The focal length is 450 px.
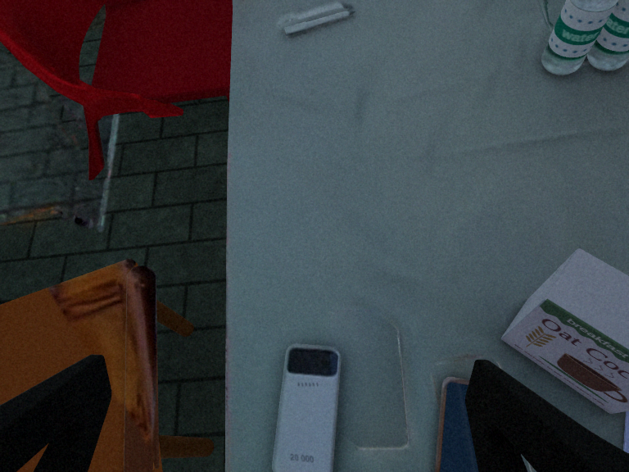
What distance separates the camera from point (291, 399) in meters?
0.554

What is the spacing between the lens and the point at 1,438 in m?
0.074

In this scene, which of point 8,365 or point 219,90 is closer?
point 8,365

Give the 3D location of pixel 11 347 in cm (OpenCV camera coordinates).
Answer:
(-56.3, 20.7, 84.4)

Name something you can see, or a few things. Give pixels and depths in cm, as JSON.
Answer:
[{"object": "pen", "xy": [297, 28], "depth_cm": 85.0}, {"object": "white power bank", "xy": [298, 430], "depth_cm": 53.8}, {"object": "clear water bottle", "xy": [565, 34], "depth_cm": 66.8}]

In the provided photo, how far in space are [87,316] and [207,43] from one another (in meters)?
0.755

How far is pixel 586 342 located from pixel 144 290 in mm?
709

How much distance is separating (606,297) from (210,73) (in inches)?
39.93

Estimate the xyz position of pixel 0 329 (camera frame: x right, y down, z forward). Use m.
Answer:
(-0.598, 0.177, 0.863)

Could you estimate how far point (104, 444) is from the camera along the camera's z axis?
29.46 inches

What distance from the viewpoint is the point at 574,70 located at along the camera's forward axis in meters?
0.729

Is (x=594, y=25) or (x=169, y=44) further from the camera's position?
(x=169, y=44)

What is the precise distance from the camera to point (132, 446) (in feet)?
2.382

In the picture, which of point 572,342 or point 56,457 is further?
point 572,342

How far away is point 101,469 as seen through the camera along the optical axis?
0.732 meters

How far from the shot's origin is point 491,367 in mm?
103

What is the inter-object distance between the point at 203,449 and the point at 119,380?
1.027ft

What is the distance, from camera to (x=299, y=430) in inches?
21.18
